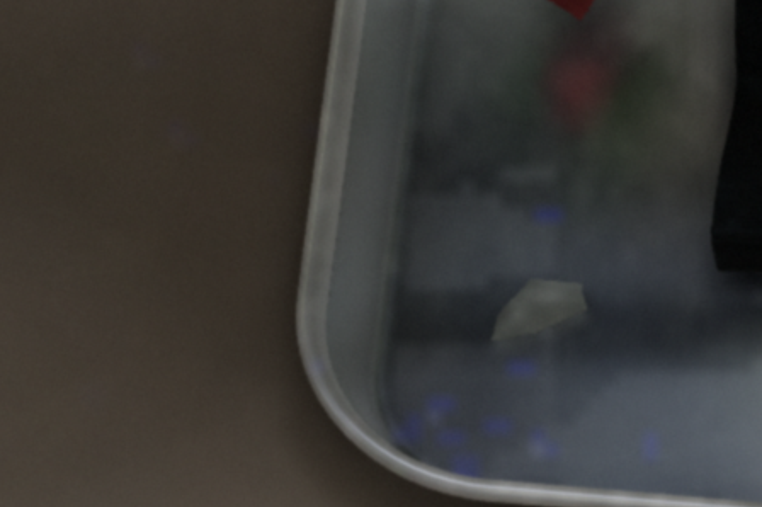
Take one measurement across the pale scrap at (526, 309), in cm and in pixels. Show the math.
Real size ≈ 2.3 cm
Endpoints: (495, 324), (582, 284)
Size in the image = √((582 − 495)² + (324 − 284)²) = 96 px
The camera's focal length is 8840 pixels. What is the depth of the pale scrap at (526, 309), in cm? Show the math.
Distance = focal length × real size / size in the image = 8840 × 2.3 / 96 = 211.8 cm
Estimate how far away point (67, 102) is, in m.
2.062
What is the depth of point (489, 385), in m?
2.019
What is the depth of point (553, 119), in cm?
205.7
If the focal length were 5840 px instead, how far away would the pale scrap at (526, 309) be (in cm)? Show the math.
Distance = focal length × real size / size in the image = 5840 × 2.3 / 96 = 139.9 cm
